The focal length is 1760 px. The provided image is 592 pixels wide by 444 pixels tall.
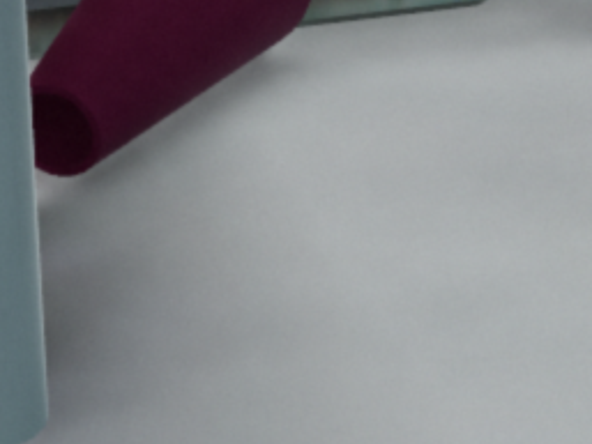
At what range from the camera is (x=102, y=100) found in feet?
1.22

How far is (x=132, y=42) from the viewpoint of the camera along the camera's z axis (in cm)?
38.4

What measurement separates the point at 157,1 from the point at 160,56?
0.60 inches

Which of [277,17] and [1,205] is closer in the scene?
[1,205]

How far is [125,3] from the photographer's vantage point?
39.3cm

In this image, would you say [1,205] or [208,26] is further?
[208,26]

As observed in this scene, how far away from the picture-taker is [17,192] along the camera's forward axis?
0.25 metres

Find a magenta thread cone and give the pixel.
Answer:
[169, 26]

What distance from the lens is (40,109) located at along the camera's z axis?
389mm

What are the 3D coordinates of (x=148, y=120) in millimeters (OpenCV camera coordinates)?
(-33, -22, 389)

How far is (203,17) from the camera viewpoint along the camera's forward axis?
0.40 metres

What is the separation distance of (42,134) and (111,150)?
18 mm

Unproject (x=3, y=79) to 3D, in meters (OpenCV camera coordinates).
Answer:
(-0.041, -0.020, 0.246)

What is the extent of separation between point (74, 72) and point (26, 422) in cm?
12.3

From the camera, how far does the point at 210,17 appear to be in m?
0.41

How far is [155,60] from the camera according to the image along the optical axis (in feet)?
1.27
